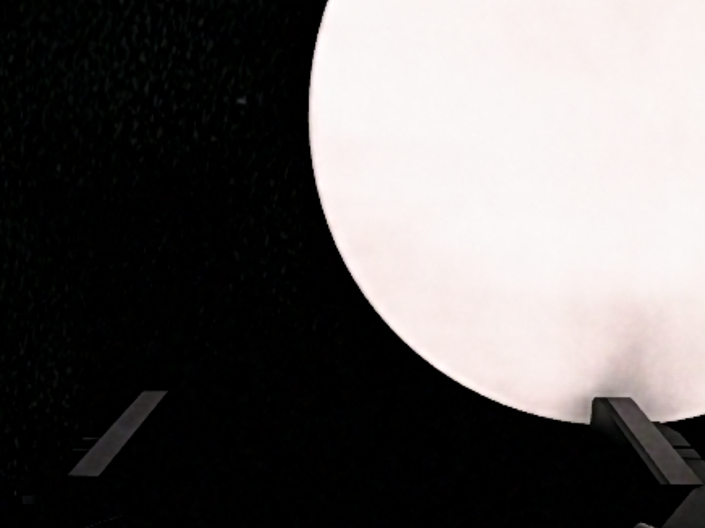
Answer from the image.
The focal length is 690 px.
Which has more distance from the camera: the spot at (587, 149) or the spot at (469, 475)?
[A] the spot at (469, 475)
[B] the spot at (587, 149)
[A] the spot at (469, 475)
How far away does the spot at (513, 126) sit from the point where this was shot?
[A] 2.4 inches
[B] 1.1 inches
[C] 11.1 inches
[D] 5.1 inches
[D] 5.1 inches
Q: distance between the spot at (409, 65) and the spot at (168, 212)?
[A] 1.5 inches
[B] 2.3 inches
[B] 2.3 inches
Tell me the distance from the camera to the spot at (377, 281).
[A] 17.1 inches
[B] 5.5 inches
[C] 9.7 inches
[B] 5.5 inches
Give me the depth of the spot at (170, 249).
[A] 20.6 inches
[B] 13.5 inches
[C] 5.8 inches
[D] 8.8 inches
[C] 5.8 inches
